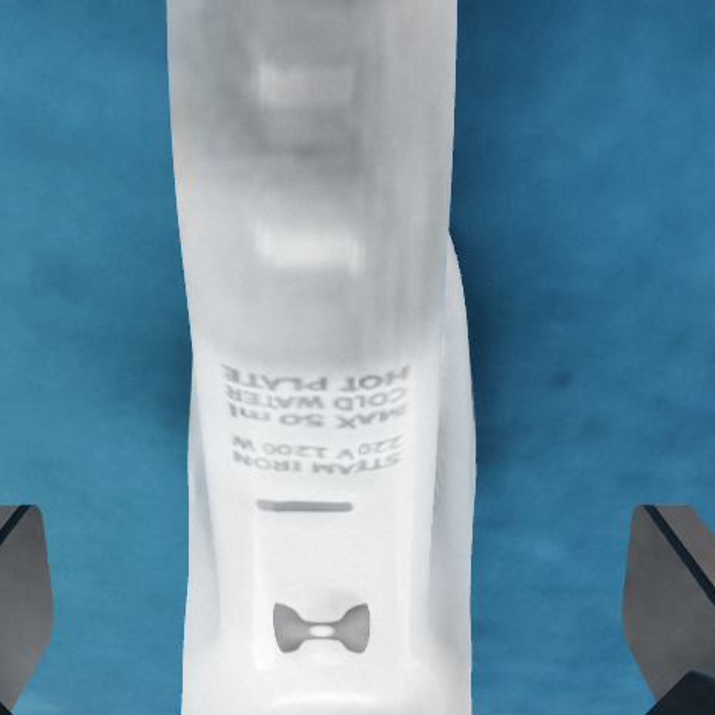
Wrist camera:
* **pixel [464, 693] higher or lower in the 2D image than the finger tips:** lower
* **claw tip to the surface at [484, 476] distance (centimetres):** 11
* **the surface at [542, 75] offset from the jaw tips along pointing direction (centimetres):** 5
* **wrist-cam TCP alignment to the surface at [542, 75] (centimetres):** right by 4, then up by 7
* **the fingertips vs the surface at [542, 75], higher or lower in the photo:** lower
